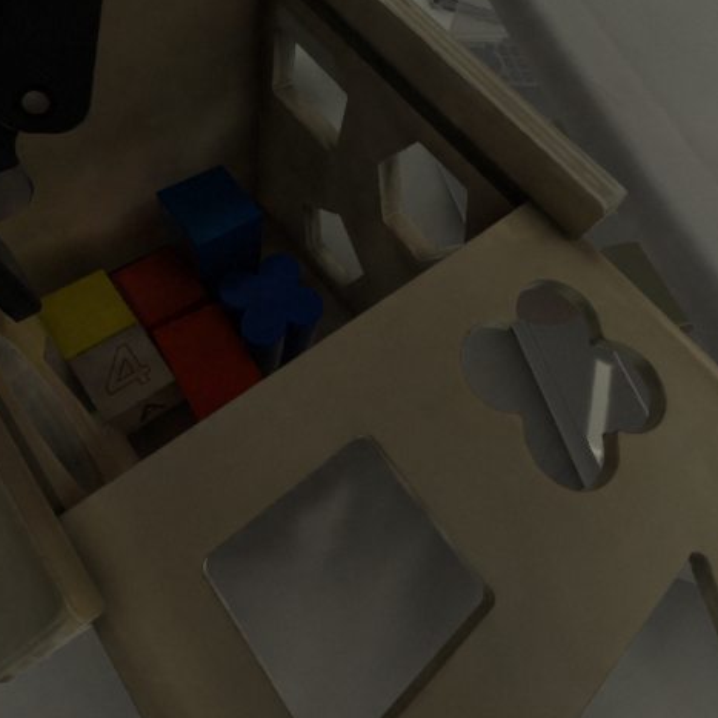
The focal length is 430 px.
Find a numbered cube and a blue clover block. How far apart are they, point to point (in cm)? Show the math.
Numbered cube: at (131, 385), depth ≈ 16.1 cm
Blue clover block: at (266, 297), depth ≈ 17.2 cm
Offset across the image ≈ 6.0 cm
Depth offset = 17.2 − 16.1 = 1.1 cm
Total distance = √(offset across the image² + depth offset²) = √(6.0² + 1.1²) = 6.1 cm
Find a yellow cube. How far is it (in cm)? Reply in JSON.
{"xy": [99, 312], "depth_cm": 16.9}
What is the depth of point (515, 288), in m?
0.096
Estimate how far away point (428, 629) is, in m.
0.183
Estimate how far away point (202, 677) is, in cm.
6.1
